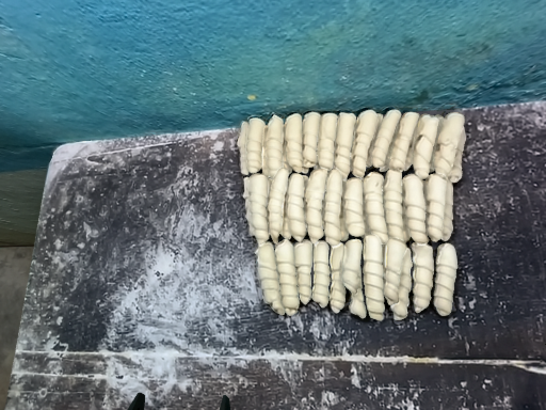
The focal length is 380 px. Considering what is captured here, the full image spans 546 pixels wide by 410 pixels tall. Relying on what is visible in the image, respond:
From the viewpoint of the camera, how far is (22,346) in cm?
55.5

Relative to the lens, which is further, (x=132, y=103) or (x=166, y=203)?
(x=166, y=203)

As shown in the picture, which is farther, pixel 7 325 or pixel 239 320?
pixel 7 325

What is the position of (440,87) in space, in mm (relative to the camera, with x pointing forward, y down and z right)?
(498, -154, 219)

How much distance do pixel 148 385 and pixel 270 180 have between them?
1.048 feet

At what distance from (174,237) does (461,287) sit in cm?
39.2

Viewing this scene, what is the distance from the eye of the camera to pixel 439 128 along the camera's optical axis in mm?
522

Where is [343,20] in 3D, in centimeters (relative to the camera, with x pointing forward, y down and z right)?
(38.1, -18.3, 7.1)

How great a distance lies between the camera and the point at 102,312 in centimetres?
54.8

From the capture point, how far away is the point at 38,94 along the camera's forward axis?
1.670ft

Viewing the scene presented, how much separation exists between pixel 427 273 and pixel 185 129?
415mm

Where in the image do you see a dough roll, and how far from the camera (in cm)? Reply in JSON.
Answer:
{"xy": [353, 268], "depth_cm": 47.1}

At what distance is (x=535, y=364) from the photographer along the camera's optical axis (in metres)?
0.435

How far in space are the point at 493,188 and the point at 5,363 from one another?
167.5 centimetres

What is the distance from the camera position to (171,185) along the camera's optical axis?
1.935ft

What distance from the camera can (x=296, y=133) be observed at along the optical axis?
53.7cm

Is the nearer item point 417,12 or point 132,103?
point 417,12

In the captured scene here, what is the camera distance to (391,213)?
48.3cm
